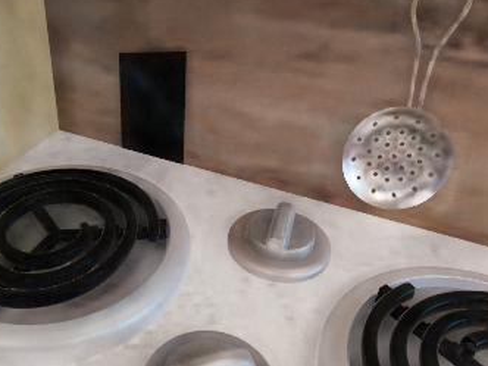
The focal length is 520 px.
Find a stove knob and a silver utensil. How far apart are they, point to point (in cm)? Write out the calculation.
Stove knob: pixel (274, 234), depth ≈ 25.6 cm
Silver utensil: pixel (422, 181), depth ≈ 26.7 cm
Difference in the image plane ≈ 8.2 cm
Depth difference = 26.7 - 25.6 = 1.1 cm
Straight-line distance = √(difference in the image plane² + depth difference²) = √(8.2² + 1.1²) = 8.3 cm
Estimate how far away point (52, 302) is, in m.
0.22
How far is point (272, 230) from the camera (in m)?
0.26
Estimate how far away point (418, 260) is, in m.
0.27
